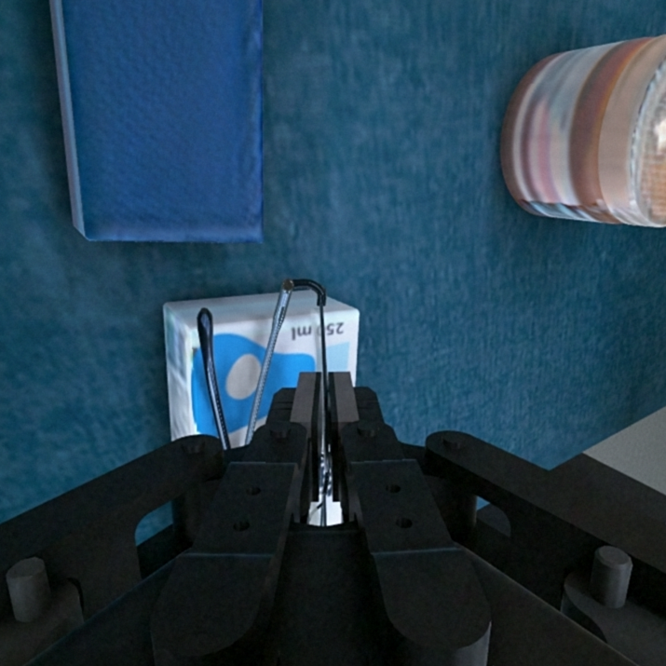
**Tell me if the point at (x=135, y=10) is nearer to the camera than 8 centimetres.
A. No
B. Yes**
A

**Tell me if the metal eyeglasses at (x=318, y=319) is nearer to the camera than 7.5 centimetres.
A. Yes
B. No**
B

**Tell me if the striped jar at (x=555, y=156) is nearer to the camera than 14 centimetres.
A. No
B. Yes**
A

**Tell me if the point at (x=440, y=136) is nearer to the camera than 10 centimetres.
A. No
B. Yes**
A

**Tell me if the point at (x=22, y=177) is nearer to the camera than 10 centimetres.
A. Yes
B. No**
B

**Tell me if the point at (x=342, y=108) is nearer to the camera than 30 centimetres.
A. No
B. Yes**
B

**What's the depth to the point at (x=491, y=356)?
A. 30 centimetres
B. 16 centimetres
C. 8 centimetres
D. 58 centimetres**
A

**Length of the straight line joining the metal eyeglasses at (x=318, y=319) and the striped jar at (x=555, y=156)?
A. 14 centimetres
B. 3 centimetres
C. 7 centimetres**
A

